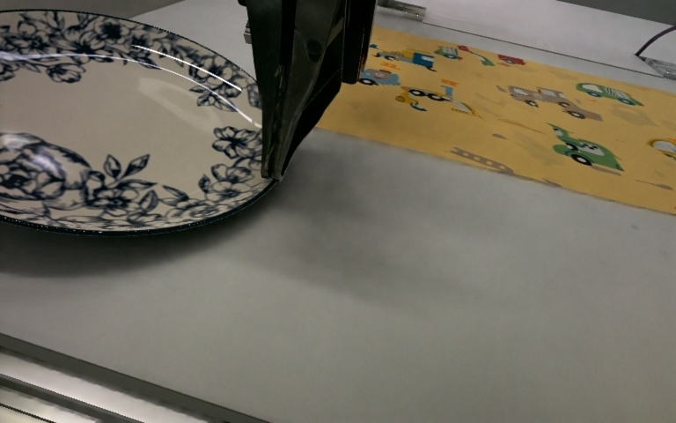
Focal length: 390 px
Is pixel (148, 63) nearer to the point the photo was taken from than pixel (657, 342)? no
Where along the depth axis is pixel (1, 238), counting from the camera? approx. 0.193 metres
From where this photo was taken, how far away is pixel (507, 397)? approx. 0.170 metres
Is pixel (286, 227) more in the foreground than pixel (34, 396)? no
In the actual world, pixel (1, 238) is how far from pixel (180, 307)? approx. 0.100 metres
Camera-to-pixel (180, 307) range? approx. 0.179 metres
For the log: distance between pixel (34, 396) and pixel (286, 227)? approx. 0.135 metres
